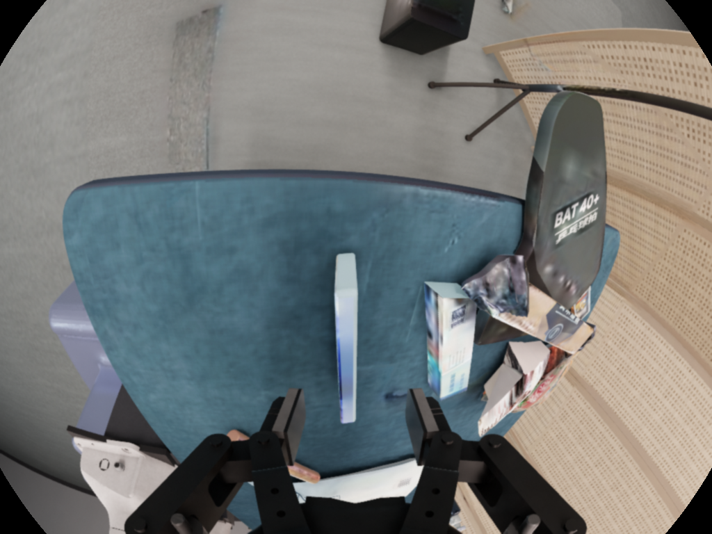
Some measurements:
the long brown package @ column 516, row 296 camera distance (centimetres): 19
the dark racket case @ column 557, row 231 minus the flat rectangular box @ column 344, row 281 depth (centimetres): 6
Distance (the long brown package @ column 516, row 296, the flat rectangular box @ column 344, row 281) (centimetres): 13
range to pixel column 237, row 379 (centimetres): 25
